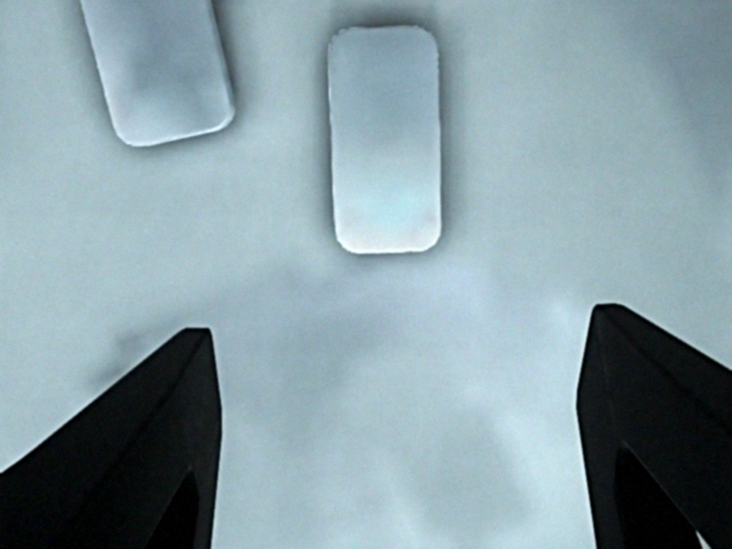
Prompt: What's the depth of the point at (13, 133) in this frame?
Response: 14.6 cm

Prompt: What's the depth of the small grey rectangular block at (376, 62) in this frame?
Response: 13.8 cm

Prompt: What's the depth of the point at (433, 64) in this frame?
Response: 13.8 cm

